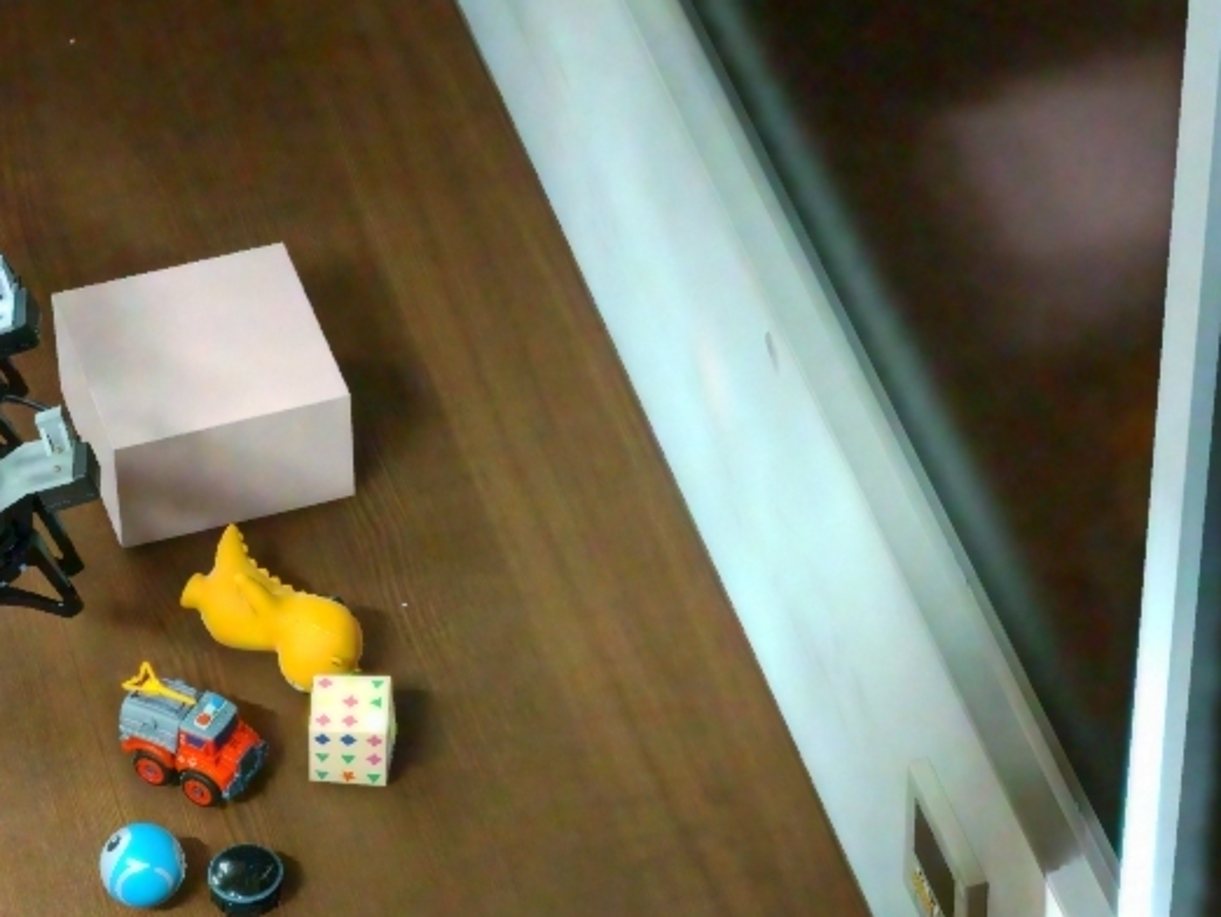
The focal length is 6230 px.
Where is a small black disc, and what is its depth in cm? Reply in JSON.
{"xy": [239, 876], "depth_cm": 443.0}
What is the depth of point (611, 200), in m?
4.751
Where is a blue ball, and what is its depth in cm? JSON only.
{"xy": [160, 859], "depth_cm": 441.5}
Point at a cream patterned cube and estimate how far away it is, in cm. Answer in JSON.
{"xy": [345, 705], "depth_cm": 450.7}
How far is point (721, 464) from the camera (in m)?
4.583
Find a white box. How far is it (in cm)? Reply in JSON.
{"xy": [225, 391], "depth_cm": 467.7}
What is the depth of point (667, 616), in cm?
464.0
